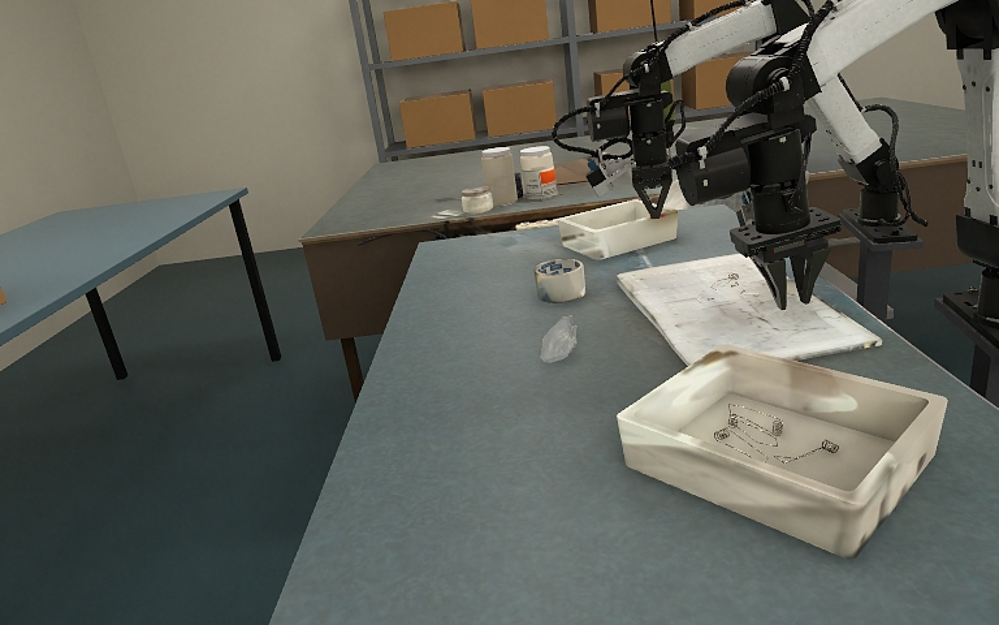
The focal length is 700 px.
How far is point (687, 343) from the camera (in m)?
0.95
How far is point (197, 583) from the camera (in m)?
1.76
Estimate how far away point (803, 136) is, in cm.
73.1
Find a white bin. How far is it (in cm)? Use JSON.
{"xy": [587, 231], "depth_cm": 135.7}
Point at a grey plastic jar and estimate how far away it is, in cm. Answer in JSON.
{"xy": [498, 188], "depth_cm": 187.9}
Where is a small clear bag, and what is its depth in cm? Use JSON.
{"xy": [562, 339], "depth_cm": 97.2}
